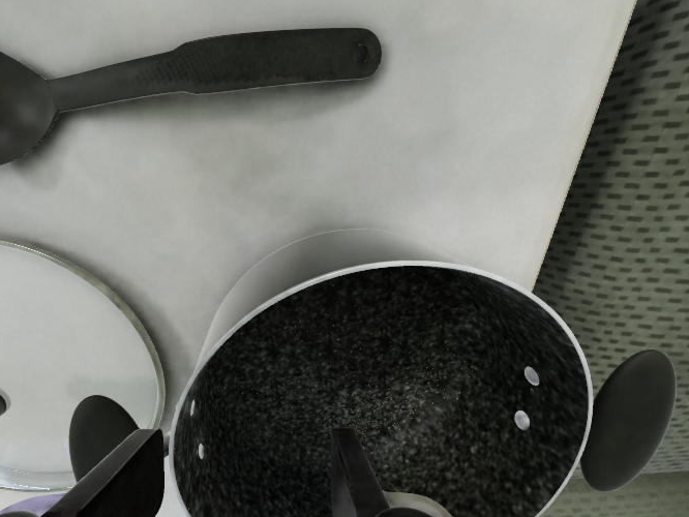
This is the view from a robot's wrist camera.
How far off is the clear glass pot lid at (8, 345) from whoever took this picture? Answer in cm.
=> 17.5 centimeters
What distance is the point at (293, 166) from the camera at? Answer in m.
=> 0.227 meters
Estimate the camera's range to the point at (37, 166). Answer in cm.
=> 18.7 centimeters
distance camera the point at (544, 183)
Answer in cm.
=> 27.4 centimeters
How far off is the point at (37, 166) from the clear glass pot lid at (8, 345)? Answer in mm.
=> 123 millimeters
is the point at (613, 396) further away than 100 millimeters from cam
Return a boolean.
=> true
